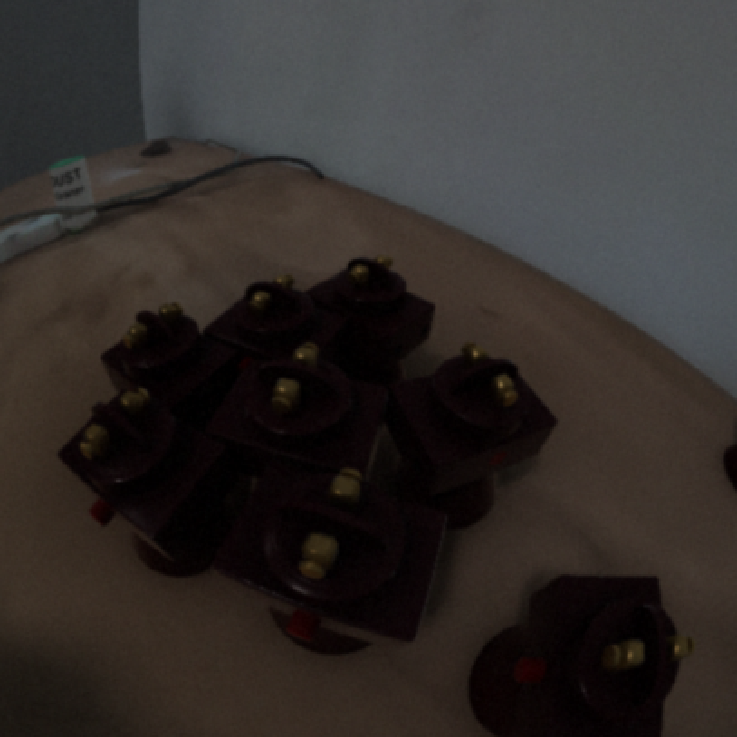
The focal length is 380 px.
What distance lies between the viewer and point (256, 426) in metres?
0.10

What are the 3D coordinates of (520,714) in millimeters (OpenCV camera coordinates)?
(37, 83, 58)

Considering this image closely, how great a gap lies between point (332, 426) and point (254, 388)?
0.03 metres

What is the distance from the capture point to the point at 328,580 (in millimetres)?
65

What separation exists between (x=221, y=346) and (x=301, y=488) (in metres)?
0.07

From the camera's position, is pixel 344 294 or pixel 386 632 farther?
pixel 344 294

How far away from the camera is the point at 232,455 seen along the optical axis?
4.07 inches

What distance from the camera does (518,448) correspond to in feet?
0.36

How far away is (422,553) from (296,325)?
8.3 cm

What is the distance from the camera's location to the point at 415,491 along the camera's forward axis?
13.0 cm

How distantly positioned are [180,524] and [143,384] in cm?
5.1

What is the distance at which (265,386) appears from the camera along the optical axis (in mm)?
102

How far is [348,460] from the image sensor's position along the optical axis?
9.6 cm

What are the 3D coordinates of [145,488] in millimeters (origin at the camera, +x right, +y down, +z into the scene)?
(-56, 31, 81)

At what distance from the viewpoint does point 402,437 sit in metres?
0.12

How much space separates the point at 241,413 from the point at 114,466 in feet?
0.13

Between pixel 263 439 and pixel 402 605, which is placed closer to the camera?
pixel 402 605

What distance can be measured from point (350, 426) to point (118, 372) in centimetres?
8.4

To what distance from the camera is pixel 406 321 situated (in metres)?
0.14

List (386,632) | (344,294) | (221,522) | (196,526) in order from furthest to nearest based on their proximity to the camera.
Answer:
(344,294) > (221,522) > (196,526) > (386,632)

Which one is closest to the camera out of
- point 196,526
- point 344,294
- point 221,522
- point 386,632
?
point 386,632

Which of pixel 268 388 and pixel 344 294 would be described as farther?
pixel 344 294

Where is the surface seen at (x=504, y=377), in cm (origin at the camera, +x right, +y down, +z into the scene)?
(3.8, 0.3, 10.0)
